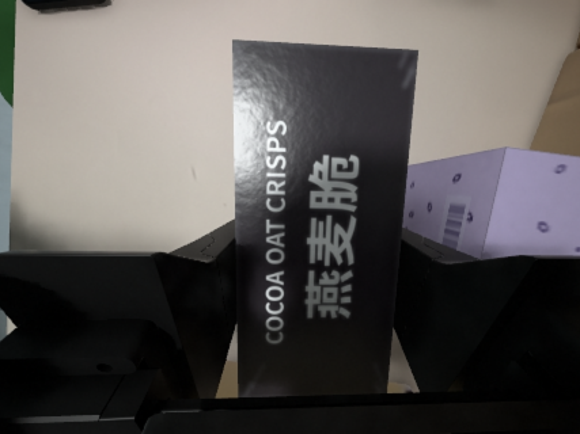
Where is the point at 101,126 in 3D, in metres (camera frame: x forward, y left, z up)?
(0.221, 0.179, 0.086)

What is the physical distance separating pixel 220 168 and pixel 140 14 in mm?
152

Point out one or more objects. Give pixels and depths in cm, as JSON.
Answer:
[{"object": "black snack box", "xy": [294, 257], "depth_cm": 7.5}]

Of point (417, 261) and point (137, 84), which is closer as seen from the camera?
point (417, 261)

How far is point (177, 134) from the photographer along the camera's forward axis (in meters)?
0.222

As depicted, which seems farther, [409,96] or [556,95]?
[556,95]

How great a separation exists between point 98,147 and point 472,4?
1.266 ft

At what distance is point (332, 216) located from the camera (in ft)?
0.239

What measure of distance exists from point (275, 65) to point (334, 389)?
4.47 inches

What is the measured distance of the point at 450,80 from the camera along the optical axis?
0.213 metres

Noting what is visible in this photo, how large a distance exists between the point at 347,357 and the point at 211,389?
0.046 m

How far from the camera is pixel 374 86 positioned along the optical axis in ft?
0.220

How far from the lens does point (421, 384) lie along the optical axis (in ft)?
0.221

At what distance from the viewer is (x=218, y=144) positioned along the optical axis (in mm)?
223

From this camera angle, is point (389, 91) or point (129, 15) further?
point (129, 15)

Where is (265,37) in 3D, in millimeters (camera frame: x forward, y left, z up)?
(210, 21, 169)

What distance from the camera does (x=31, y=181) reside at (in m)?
0.228

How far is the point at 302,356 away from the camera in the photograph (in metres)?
0.080
